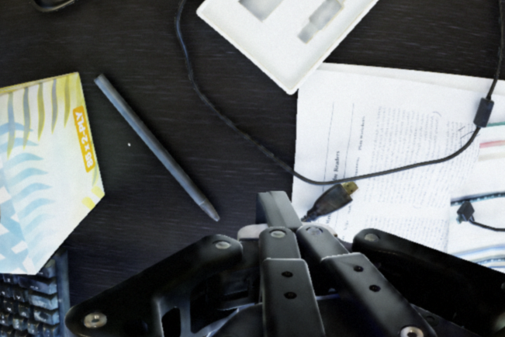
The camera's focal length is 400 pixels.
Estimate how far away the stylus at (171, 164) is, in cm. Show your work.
Actual span ≈ 15.6 cm
Edge pixels: (97, 76), (217, 220)
Apparent span = sqrt((217 - 97)^2 + (220 - 76)^2) = 187 px
Depth = focal length * actual span / apparent span = 400 * 15.6 / 187 = 33.4 cm
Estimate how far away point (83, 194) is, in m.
0.31
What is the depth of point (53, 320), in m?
0.36
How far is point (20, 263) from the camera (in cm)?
22.6
